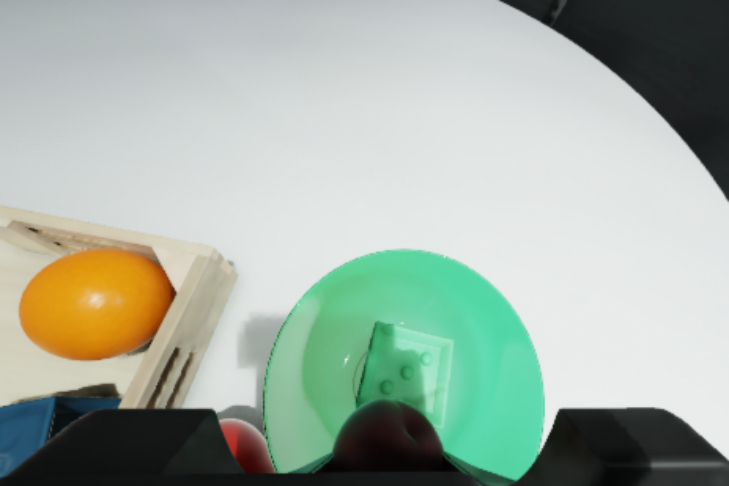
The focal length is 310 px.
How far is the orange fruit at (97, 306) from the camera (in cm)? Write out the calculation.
Actual size ≈ 6.5 cm
Edges: (97, 248), (97, 359)
Size in pixels = 359 - 248 = 111 px
Depth = focal length * actual size / size in pixels = 310 * 6.5 / 111 = 18.2 cm
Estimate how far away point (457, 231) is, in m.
0.313
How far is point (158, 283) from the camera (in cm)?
19.5
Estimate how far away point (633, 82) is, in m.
0.917
